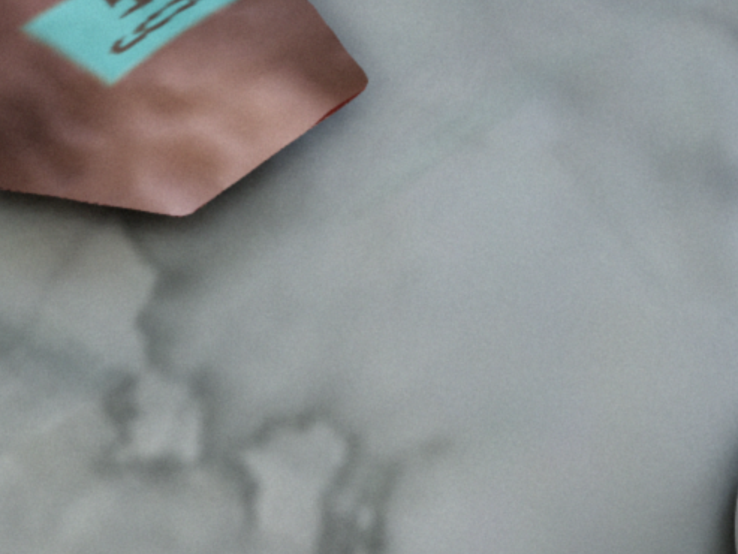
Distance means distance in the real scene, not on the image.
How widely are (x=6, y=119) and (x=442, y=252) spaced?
62 millimetres

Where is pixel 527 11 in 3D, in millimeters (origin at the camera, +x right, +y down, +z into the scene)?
(23, -39, 202)

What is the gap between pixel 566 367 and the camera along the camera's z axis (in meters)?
0.192

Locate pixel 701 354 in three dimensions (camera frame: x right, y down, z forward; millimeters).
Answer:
(47, 11, 197)

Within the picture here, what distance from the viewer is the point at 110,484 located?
174 mm

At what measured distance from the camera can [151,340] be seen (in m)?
0.179

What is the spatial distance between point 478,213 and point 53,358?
2.45 inches

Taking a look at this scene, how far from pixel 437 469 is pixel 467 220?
3.5 cm

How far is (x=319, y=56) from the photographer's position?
18.2cm

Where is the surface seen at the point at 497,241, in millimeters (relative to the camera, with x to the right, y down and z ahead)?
(18, -5, 193)

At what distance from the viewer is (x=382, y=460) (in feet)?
0.600

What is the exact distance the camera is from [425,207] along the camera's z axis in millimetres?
192

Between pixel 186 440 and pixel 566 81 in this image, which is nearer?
pixel 186 440

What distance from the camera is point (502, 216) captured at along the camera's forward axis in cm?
19.4

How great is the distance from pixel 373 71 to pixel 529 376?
0.158ft

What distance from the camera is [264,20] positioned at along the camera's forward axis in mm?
180

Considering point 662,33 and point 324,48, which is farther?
point 662,33

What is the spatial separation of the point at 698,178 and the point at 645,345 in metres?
0.027

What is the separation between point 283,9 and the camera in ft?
0.597

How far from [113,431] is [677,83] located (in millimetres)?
98
